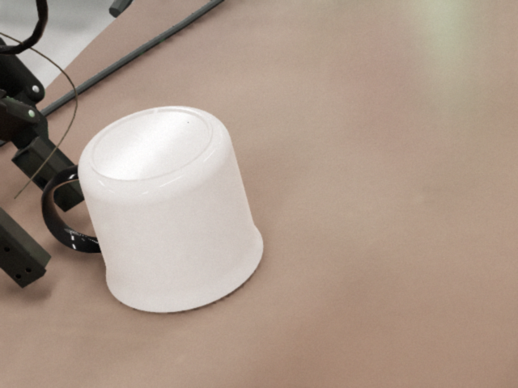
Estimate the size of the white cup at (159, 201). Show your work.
True size ~ 11.6 cm
Edge pixels: (94, 136), (242, 283)
Size in pixels = sqrt((242 - 94)**2 + (283 - 136)**2) = 209 px
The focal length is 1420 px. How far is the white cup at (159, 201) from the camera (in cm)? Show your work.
Distance = focal length * true size / size in pixels = 1420 * 11.6 / 209 = 78.8 cm
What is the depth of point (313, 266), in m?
0.792
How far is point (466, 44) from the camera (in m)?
0.953
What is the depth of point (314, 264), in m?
0.793
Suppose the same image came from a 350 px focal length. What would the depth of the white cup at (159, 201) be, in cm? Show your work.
Distance = focal length * true size / size in pixels = 350 * 11.6 / 209 = 19.4 cm
